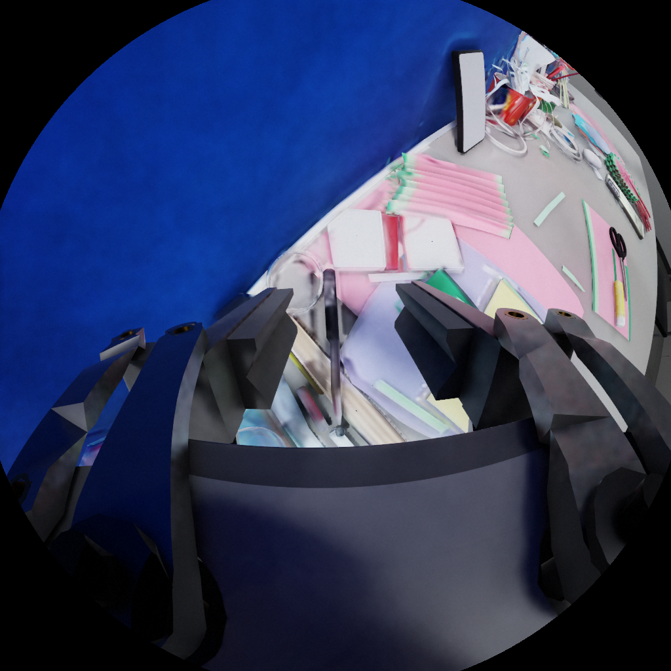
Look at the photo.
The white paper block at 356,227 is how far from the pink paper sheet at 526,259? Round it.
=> 20 centimetres.
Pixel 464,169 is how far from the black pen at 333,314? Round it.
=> 24 centimetres.
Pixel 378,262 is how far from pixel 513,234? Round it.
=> 18 centimetres.
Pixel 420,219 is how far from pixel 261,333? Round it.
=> 22 centimetres.
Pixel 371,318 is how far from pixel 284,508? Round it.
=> 20 centimetres.
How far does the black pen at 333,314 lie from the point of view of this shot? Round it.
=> 21 centimetres.
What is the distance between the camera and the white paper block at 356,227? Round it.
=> 21 centimetres.
